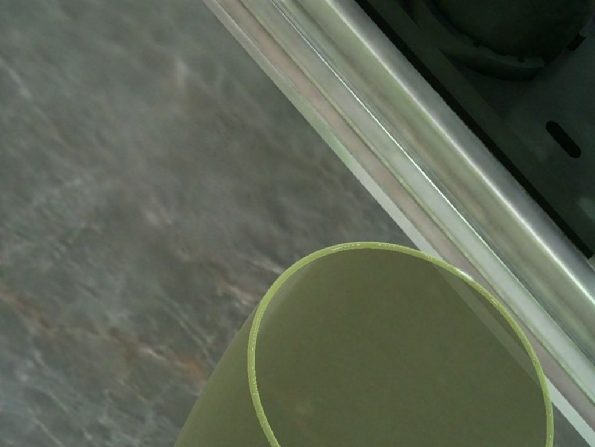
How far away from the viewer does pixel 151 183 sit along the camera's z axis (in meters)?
0.64

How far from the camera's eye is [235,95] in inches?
26.40

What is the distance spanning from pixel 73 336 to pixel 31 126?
7.1 cm

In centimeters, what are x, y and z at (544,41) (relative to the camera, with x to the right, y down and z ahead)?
(8.1, -6.0, 69.2)

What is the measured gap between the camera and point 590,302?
68.7 cm

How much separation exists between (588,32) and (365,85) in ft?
0.26

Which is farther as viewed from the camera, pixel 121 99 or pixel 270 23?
pixel 270 23

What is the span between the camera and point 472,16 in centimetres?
68.7

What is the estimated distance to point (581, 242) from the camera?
0.70m

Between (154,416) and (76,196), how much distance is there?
2.89 inches

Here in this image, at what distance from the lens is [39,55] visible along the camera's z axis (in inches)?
25.53

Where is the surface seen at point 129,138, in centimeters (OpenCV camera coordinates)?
(-5.2, -2.6, 64.6)

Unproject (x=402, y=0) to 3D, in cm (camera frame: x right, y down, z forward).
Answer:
(3.5, -7.4, 70.2)

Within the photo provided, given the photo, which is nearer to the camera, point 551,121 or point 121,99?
point 121,99

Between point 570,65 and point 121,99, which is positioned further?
point 570,65

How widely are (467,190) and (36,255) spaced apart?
0.16 m

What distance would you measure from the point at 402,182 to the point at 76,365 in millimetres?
154

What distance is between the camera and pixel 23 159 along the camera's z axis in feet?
2.06

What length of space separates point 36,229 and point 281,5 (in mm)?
151

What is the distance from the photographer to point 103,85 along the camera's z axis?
2.139 ft

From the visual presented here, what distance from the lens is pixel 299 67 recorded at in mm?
713
